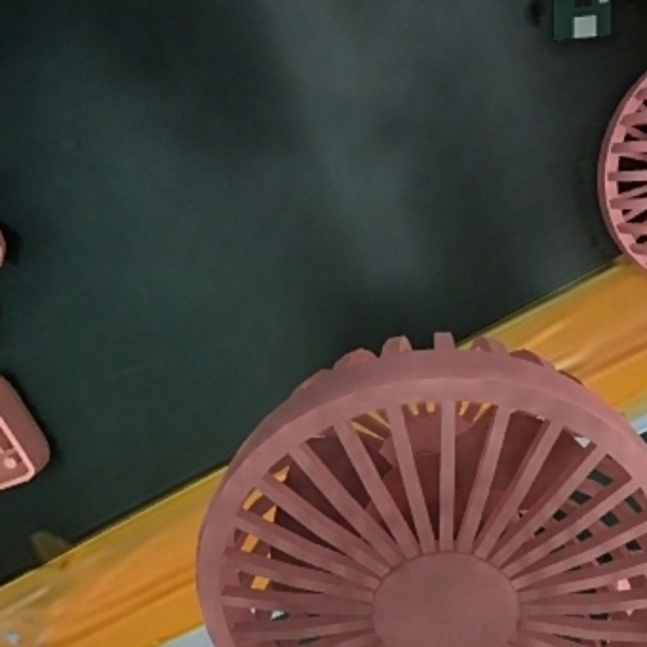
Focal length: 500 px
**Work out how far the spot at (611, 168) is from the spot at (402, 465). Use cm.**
Approximately 15.2 centimetres.

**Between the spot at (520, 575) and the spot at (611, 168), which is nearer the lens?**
The spot at (520, 575).

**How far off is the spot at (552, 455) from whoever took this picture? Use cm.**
Approximately 9.4 centimetres.

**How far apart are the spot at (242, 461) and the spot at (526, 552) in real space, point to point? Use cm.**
Approximately 5.1 centimetres.

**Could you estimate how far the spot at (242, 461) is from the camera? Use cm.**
Approximately 8.7 centimetres.

